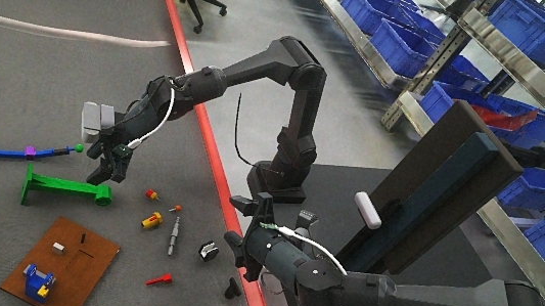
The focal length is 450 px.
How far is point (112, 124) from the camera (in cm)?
78.8
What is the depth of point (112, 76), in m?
1.230
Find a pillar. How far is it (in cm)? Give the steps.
Pixel: (104, 191)
Edges: (22, 184), (108, 185)
Span in pixels = √((108 - 22)² + (185 - 184)²) = 86 px
Actual span ≈ 16.5 cm
Distance from the camera = focal length · actual span / span in pixels = 450 · 16.5 / 86 = 86.3 cm
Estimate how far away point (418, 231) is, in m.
0.889
